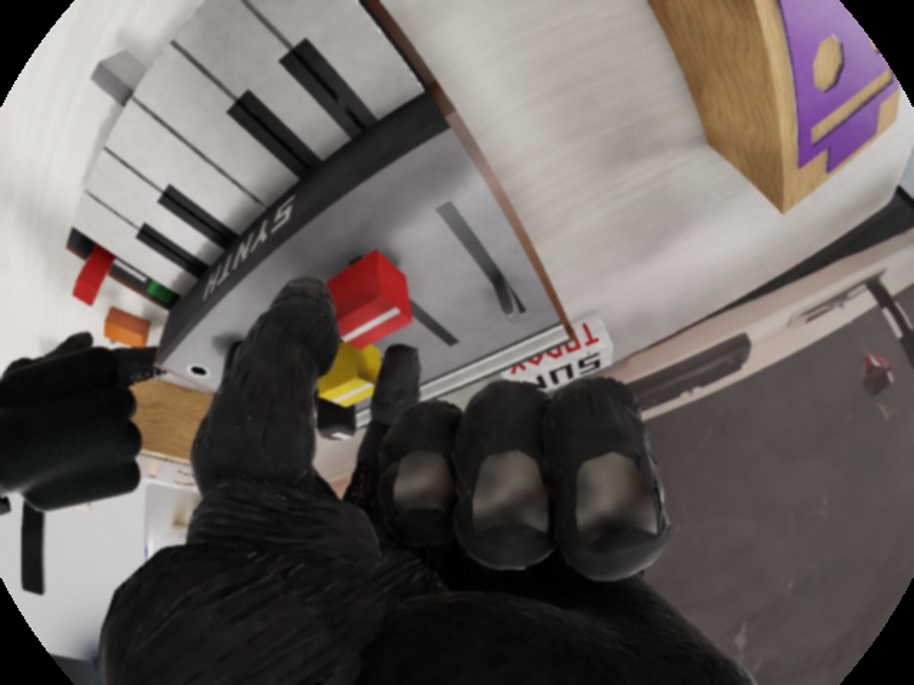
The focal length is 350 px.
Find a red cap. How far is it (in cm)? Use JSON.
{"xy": [366, 290], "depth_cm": 10.8}
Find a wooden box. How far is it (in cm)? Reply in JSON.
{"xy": [761, 137], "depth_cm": 10.9}
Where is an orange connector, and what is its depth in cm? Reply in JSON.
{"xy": [137, 331], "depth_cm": 20.1}
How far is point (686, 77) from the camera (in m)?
0.135
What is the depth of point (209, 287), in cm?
12.8
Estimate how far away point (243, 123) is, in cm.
9.1
